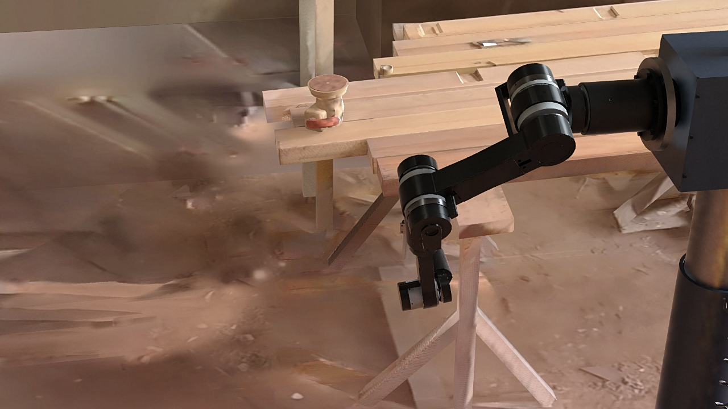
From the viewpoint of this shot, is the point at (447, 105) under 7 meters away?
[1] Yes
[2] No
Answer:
[1] Yes
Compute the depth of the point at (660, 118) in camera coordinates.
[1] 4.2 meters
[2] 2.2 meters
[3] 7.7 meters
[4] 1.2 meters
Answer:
[2] 2.2 meters
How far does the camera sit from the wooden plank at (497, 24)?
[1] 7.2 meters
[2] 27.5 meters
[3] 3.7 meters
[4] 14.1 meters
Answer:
[3] 3.7 meters
